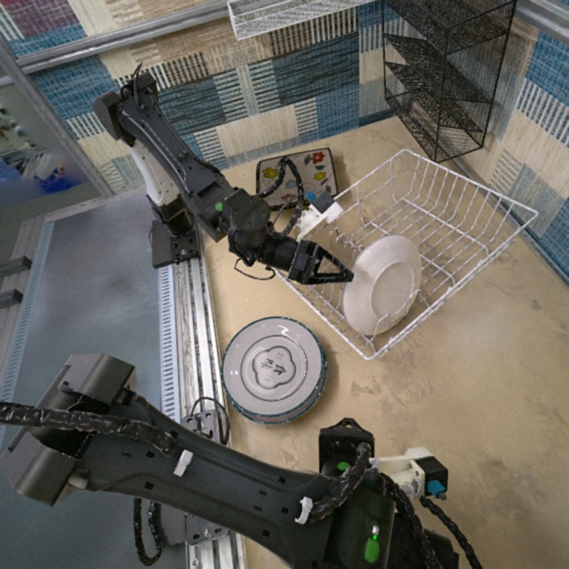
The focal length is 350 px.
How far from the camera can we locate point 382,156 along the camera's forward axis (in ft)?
3.350

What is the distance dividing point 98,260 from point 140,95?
22.95 inches

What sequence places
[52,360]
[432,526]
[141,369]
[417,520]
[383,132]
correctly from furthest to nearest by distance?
1. [383,132]
2. [52,360]
3. [141,369]
4. [432,526]
5. [417,520]

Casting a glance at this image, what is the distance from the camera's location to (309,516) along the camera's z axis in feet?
0.835

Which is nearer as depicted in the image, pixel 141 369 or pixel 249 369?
pixel 249 369

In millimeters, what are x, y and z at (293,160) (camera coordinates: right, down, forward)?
(27, -358, 1020)

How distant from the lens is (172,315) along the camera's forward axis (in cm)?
84.1

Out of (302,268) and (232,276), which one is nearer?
(302,268)

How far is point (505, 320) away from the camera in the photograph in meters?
0.681

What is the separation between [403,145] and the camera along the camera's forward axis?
103.0 cm

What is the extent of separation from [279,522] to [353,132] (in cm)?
110.1

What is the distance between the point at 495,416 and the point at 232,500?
0.528 meters

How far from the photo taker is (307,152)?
3.349 ft

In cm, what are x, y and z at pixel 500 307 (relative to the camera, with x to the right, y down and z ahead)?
(42.7, 4.5, 69.7)

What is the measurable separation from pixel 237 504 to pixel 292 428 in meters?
0.417

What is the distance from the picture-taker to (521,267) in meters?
0.737

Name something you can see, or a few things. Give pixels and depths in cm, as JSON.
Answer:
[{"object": "black mesh shelf", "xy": [428, 52], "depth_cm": 87.1}, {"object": "round plate", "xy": [285, 373], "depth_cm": 68.0}, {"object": "white dish rack", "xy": [278, 273], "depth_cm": 70.1}, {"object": "white mesh basket", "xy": [299, 17], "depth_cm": 85.0}]

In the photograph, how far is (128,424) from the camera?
8.83 inches
